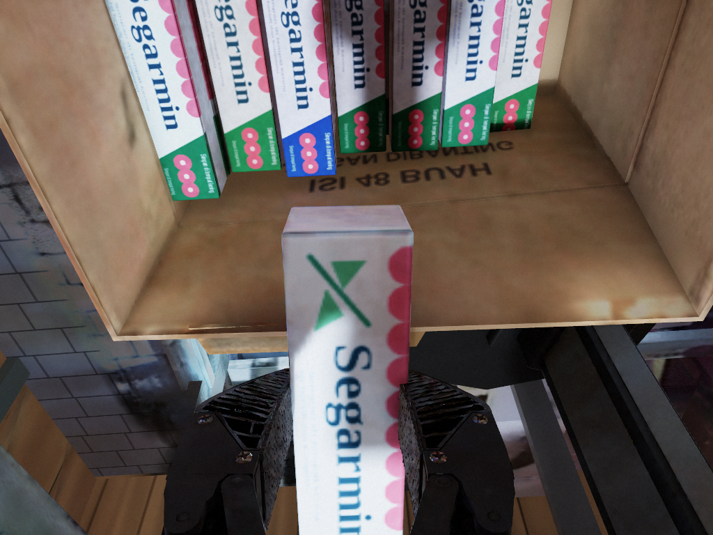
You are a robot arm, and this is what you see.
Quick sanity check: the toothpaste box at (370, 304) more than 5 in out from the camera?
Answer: Yep
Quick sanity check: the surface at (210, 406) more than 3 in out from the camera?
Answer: Yep
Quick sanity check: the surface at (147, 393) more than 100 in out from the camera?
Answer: Nope
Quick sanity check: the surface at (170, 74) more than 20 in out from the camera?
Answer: Nope
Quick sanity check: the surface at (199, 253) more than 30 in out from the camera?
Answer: Nope
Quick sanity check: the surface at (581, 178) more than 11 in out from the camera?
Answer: Yep
